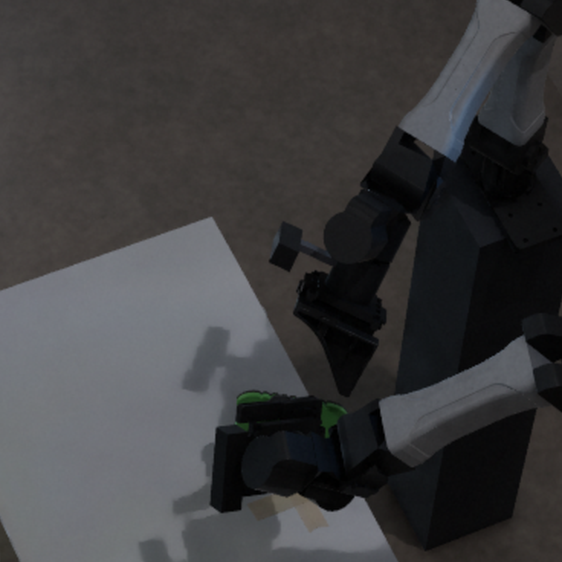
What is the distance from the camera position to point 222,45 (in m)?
4.67

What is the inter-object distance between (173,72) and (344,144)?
299 millimetres

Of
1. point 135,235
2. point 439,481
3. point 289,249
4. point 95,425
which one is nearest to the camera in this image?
point 289,249

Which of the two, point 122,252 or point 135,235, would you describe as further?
point 135,235

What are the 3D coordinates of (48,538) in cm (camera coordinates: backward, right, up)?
(-333.6, -26.6, -29.3)

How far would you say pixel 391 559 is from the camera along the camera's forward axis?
3.34m

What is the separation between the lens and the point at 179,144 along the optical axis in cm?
456.2

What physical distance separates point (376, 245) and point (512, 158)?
13.62 inches

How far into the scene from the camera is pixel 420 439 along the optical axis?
9.987 ft

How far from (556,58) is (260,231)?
0.59m

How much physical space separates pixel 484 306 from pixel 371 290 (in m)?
0.45

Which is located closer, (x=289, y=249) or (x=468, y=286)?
(x=289, y=249)

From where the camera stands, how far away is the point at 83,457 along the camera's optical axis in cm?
339.6

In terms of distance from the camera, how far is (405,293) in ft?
14.52

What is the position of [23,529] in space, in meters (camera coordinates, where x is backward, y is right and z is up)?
(-3.341, -0.294, -0.283)

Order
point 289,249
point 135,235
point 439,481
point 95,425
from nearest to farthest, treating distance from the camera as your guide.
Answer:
point 289,249 < point 95,425 < point 439,481 < point 135,235

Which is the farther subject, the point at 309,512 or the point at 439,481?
the point at 439,481

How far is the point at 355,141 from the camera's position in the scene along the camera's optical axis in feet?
15.03

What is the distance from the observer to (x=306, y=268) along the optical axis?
4.45 meters

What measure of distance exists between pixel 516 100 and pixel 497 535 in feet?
3.32

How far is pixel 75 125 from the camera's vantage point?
4573 mm

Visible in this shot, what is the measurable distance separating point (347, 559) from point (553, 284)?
0.55 m

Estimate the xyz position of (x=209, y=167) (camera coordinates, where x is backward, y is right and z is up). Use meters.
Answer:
(-4.540, -0.110, 0.176)
